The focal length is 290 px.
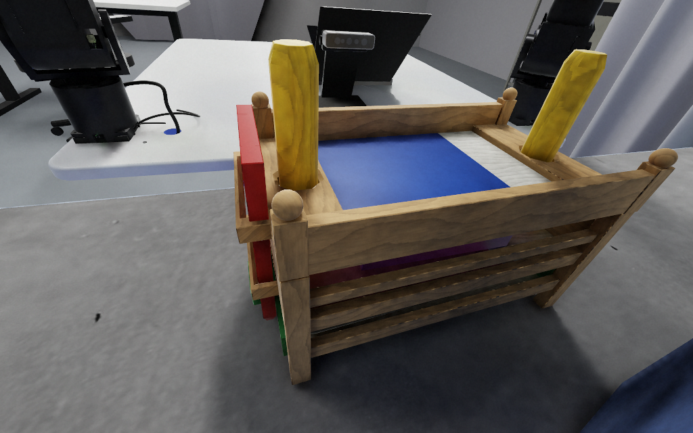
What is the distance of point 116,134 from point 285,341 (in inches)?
13.08

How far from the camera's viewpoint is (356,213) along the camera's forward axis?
0.092 meters

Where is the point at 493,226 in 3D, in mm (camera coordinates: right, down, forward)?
(59, 4, 114)

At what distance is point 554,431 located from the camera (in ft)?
0.456

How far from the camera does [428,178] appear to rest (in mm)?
149

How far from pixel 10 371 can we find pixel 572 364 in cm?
29.8

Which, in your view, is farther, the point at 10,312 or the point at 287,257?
the point at 10,312

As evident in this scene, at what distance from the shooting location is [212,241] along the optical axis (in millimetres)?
223

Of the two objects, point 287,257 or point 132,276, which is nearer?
point 287,257

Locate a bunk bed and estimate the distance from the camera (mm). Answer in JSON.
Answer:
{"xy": [474, 191], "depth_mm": 142}

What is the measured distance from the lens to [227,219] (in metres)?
0.244

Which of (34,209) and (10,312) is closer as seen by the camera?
(10,312)

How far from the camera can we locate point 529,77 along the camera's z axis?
44.2 centimetres

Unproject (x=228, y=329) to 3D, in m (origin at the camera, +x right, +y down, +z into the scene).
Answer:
(-0.069, 0.066, 0.168)

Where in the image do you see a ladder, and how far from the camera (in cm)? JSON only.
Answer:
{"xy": [257, 197], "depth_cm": 10.0}

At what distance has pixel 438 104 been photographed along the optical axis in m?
0.190

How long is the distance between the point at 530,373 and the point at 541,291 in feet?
0.161

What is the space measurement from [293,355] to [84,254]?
0.183m

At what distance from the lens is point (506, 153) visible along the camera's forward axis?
0.589ft
